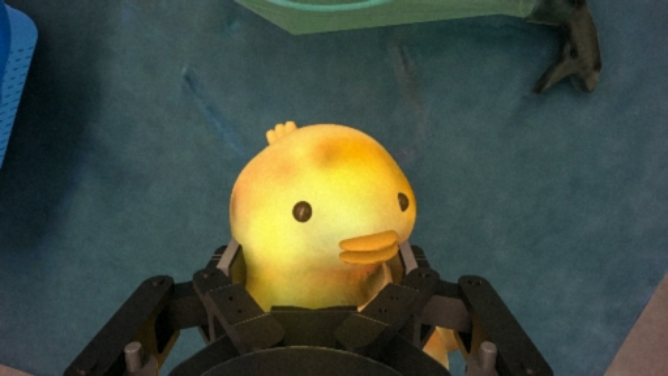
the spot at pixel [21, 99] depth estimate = 35.2 cm.
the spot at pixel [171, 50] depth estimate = 33.5 cm.
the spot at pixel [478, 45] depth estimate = 32.5 cm.
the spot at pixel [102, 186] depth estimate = 37.4 cm.
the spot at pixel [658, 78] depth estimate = 32.8 cm.
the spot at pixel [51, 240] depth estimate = 39.3 cm.
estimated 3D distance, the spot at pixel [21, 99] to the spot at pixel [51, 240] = 12.8 cm.
